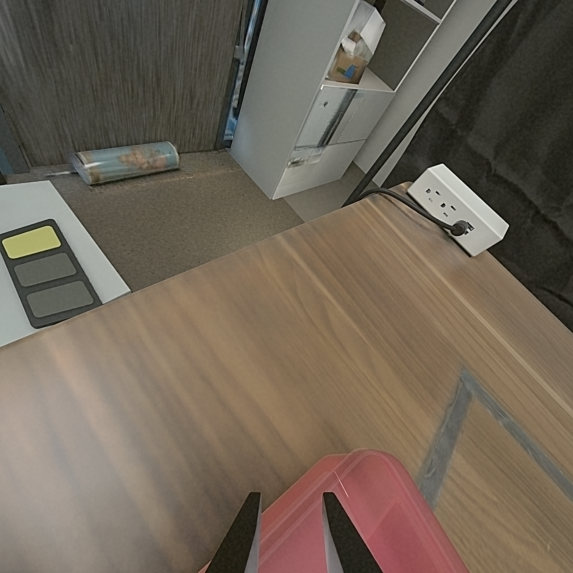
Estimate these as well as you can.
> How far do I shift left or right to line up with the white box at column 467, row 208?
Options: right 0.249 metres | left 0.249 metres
right 0.249 metres
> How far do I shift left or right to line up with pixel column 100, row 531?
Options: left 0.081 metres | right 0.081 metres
left 0.081 metres
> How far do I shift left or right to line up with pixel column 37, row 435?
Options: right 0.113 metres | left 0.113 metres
left 0.113 metres
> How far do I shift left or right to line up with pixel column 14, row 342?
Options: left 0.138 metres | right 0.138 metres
left 0.138 metres
